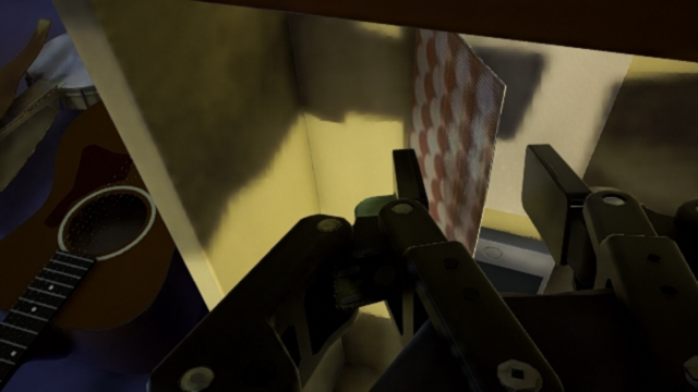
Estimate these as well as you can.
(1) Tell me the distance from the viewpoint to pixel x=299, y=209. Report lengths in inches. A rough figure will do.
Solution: ~10in
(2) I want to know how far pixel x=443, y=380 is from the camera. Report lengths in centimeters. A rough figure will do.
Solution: ~8cm
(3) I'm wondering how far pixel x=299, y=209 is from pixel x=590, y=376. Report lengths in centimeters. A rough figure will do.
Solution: ~18cm
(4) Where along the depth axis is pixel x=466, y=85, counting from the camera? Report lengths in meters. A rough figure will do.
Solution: ~0.15m
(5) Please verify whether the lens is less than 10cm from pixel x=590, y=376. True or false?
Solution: true
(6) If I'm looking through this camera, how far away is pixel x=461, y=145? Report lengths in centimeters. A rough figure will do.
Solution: ~17cm
